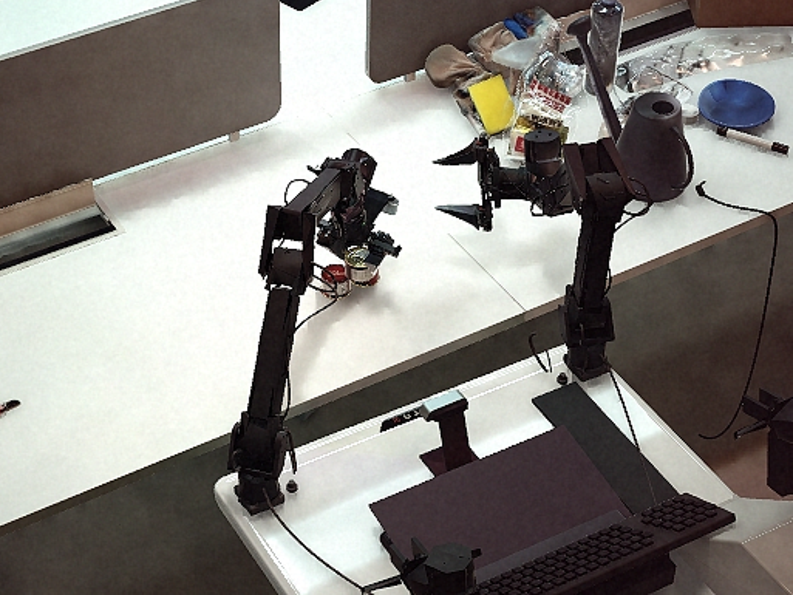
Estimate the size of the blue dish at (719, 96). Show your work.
Actual span ≈ 14.9 cm
Edge pixels: (697, 103), (774, 103)
Span in the image = 774 - 697 = 77 px
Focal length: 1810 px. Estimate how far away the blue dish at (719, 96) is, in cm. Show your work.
Distance from the camera = focal length · actual span / span in the image = 1810 · 14.9 / 77 = 350.2 cm
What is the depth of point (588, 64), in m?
3.41
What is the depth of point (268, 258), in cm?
273.3
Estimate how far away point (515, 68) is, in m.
3.49
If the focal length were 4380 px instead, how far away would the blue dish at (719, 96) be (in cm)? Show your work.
Distance from the camera = focal length · actual span / span in the image = 4380 · 14.9 / 77 = 847.6 cm
